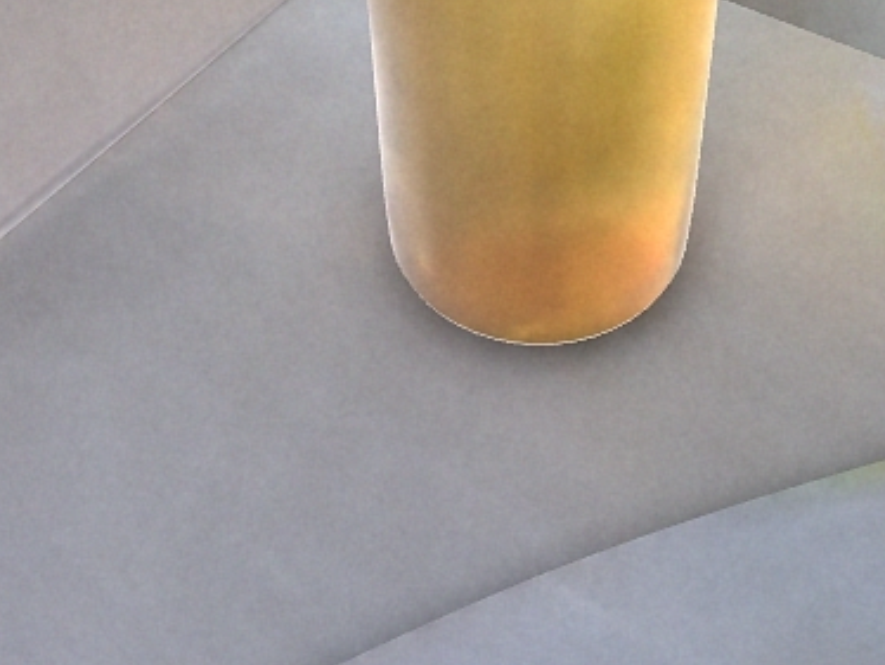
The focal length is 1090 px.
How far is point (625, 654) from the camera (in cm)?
22.4
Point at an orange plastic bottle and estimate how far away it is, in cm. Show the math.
Pixel: (573, 114)
Endpoints: (373, 63), (711, 49)
Size in the image = √((711 - 373)² + (63 - 49)²) = 338 px
Actual size ≈ 7.1 cm
Depth = focal length × actual size / size in the image = 1090 × 7.1 / 338 = 22.9 cm
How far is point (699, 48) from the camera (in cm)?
22.2
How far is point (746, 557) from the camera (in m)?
0.235
